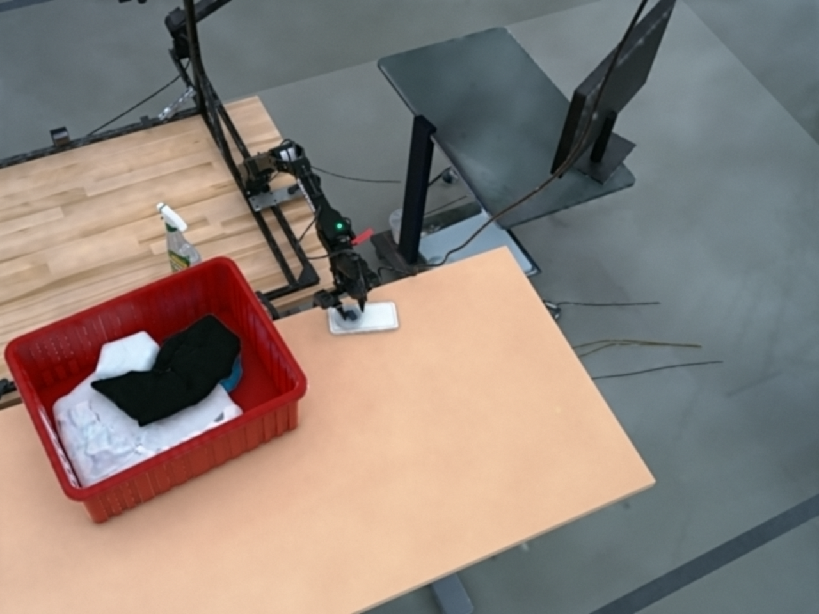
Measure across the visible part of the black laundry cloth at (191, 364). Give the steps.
Physical size ≈ 32.8 cm
Opposite edges: (118, 408), (239, 337)
Apparent size = sqrt((239 - 118)^2 + (408 - 337)^2) = 140 px
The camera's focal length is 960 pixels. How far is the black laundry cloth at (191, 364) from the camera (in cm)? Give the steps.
Distance from the camera = focal length * physical size / apparent size = 960 * 32.8 / 140 = 224.9 cm
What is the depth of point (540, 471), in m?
2.33
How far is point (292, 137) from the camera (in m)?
4.03
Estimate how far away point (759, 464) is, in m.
3.33
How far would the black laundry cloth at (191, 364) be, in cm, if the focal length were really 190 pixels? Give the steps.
Distance from the camera = focal length * physical size / apparent size = 190 * 32.8 / 140 = 44.5 cm
